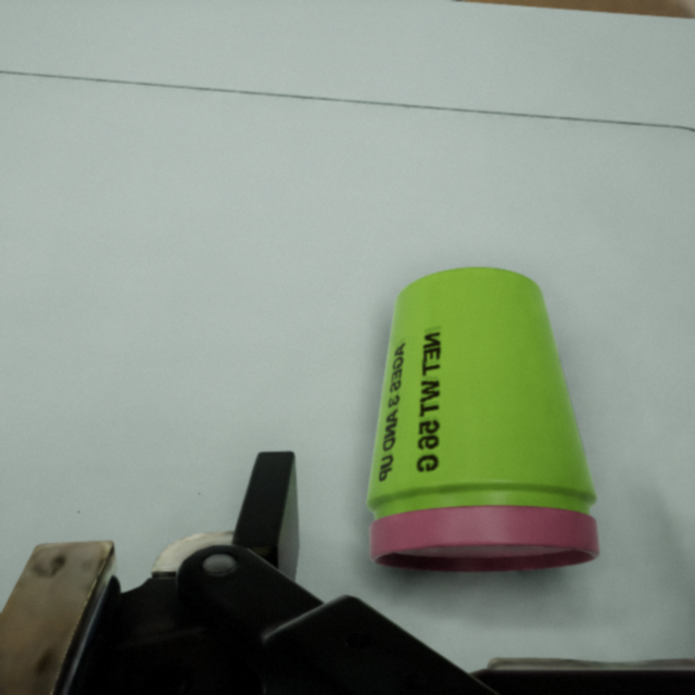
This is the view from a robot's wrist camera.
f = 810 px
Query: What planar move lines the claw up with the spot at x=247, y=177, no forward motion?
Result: Left by 61 millimetres, then up by 54 millimetres.
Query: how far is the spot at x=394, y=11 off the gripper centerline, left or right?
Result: Left by 22 millimetres.
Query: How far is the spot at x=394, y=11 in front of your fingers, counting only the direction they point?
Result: 82 millimetres.
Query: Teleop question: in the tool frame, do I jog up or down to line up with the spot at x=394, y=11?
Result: Up.
